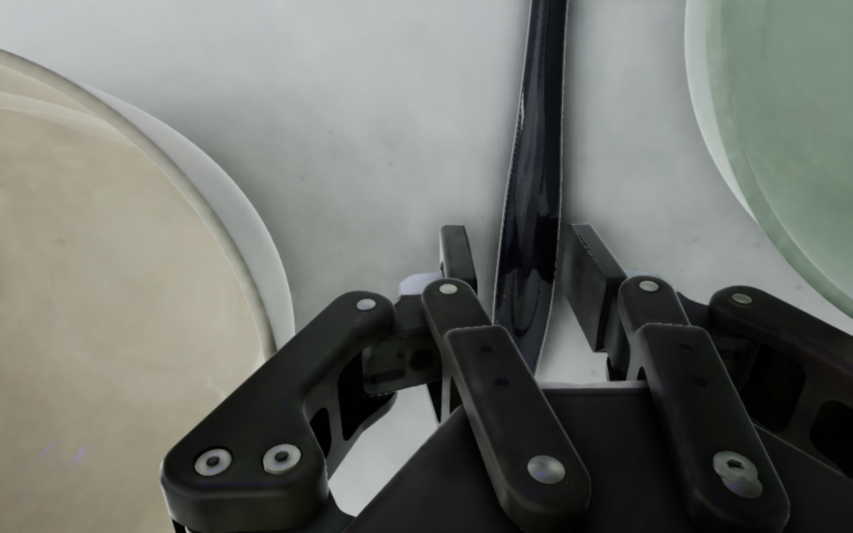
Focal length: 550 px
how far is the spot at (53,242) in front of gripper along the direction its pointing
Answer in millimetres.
24 millimetres
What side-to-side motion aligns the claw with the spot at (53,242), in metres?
0.156 metres to the left
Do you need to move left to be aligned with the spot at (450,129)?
yes
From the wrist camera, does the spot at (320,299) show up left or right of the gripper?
left
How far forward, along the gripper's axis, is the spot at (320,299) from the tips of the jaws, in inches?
0.6 inches
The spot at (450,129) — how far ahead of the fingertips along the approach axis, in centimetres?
2.3 centimetres
